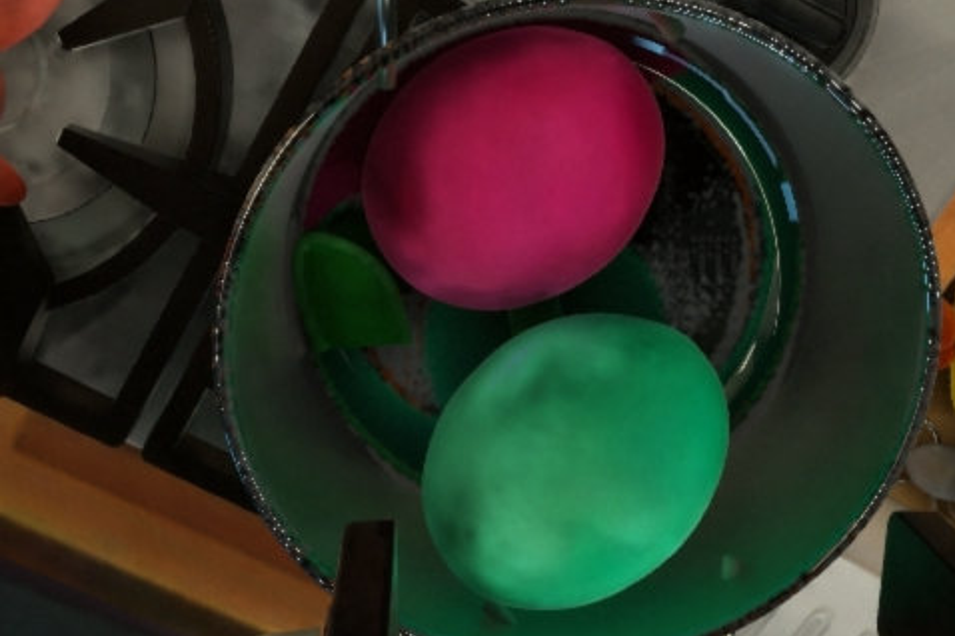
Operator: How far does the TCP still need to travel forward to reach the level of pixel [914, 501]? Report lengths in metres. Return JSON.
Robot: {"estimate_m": 0.246}
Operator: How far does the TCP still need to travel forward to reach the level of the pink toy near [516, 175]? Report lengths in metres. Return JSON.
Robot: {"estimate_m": 0.050}
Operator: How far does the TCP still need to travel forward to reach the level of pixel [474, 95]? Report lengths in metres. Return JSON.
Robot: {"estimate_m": 0.053}
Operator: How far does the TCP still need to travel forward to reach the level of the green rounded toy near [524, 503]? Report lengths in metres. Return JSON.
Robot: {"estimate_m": 0.031}
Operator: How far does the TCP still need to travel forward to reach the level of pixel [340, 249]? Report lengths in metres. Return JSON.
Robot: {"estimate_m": 0.074}
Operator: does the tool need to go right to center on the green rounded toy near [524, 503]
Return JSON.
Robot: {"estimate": false}
